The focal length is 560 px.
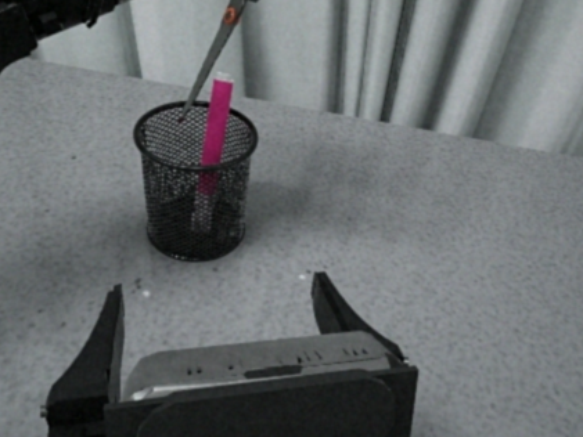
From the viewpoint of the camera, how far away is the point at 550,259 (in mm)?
515

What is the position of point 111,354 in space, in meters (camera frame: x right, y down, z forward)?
(-0.077, 0.059, 0.246)

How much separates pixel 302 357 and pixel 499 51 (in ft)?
1.833

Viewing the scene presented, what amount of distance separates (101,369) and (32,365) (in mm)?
173

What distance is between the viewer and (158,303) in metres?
0.427

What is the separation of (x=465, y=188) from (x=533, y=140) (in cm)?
15.7

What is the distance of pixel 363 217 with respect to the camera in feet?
1.736

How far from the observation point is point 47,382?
14.58 inches

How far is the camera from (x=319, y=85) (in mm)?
689

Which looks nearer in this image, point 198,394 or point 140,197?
point 198,394

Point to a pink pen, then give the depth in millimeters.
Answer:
[220,82], 434 millimeters

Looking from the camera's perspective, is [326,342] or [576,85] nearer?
[326,342]

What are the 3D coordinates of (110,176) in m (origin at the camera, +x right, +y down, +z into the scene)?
(-0.169, -0.040, 0.533)

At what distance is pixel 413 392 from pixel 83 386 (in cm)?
13.1

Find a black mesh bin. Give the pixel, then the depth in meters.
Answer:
(226, 239), 0.460 meters

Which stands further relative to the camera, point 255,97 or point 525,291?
point 255,97

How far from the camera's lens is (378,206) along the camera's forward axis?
0.544m

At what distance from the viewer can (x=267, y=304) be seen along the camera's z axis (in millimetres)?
438

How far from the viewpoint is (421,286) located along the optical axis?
18.51 inches
